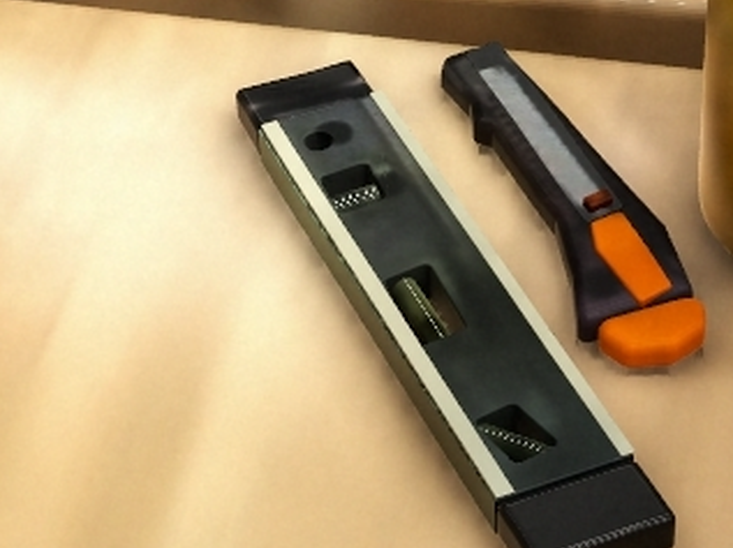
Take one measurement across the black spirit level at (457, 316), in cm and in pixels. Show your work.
True span ≈ 4.6 cm
Endpoints: (386, 362), (515, 280)
Span in pixels = sqrt((515 - 386)^2 + (362 - 280)^2) = 153 px
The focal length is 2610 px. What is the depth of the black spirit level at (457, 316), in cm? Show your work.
Depth = focal length * true span / span in pixels = 2610 * 4.6 / 153 = 78.5 cm
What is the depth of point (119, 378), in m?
0.794
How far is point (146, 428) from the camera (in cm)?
77.8
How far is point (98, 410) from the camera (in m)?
0.786
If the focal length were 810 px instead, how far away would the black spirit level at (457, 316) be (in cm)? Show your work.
Depth = focal length * true span / span in pixels = 810 * 4.6 / 153 = 24.4 cm
